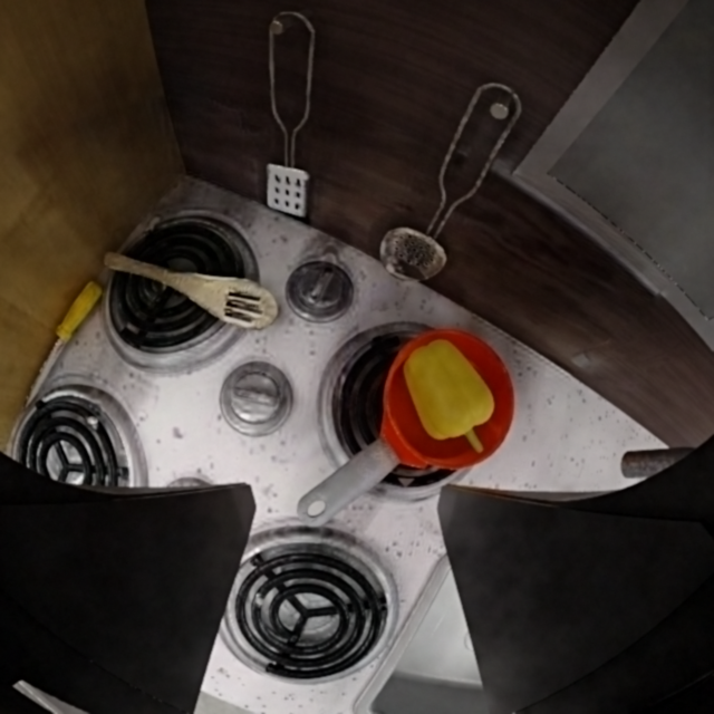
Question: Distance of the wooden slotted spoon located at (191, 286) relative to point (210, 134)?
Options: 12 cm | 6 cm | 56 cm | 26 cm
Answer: 12 cm

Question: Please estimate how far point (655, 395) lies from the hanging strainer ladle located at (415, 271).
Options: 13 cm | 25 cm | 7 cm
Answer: 25 cm

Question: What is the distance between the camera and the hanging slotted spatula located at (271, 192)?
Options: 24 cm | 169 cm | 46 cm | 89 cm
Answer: 24 cm

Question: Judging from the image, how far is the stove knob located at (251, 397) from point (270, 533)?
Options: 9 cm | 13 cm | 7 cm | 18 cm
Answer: 9 cm

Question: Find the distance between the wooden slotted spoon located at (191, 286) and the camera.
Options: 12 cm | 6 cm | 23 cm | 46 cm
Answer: 23 cm

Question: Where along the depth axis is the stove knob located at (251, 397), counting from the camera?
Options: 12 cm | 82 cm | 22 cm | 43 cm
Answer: 22 cm

